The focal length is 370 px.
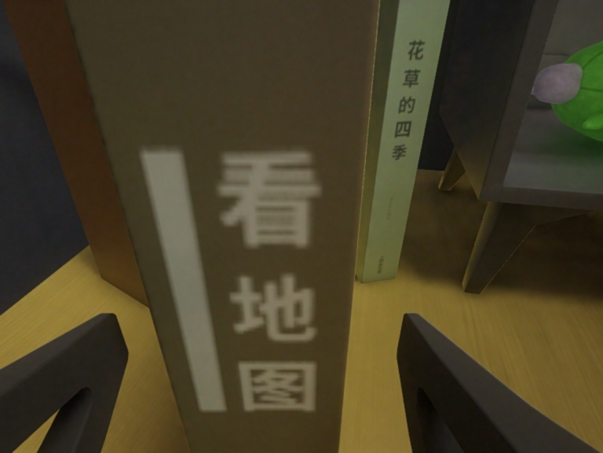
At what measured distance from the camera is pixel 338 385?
81 mm

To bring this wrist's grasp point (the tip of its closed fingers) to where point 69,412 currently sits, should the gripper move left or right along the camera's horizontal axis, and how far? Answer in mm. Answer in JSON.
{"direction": "left", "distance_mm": 35}

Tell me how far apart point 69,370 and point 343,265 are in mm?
51

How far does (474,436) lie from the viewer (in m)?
0.050

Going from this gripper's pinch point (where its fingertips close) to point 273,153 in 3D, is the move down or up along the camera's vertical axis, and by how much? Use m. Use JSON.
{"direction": "up", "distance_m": 0.035}

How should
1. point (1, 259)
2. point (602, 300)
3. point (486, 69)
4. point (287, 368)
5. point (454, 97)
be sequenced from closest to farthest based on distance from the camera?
point (287, 368) → point (486, 69) → point (602, 300) → point (454, 97) → point (1, 259)

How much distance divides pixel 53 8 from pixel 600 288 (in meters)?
0.559

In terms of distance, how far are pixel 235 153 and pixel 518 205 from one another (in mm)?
363

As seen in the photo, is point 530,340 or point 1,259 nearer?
point 530,340

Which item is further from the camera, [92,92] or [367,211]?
[367,211]

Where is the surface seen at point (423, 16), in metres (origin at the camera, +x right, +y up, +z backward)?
(0.091, 0.156, -0.275)

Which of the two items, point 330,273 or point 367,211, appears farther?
point 367,211

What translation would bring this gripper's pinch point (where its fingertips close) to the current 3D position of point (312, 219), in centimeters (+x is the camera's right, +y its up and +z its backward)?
(1.1, 2.6, 2.5)

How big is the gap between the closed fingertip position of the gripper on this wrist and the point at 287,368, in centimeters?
1.1

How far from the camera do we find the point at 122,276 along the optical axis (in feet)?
1.249

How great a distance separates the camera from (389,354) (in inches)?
12.91

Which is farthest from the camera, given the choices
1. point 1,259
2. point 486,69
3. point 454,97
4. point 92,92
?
point 1,259

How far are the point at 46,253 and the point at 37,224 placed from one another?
0.083 metres

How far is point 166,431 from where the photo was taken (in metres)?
0.269

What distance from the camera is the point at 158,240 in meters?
0.061

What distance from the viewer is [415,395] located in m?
0.073

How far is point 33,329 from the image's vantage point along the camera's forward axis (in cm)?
35.3

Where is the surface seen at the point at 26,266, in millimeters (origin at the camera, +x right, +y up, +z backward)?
(-654, -94, -878)

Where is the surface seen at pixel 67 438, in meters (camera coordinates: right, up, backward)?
(-0.043, -0.039, -0.068)

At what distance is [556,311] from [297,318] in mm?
404

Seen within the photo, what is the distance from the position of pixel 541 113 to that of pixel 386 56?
34.7 cm

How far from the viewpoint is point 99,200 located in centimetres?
33.5
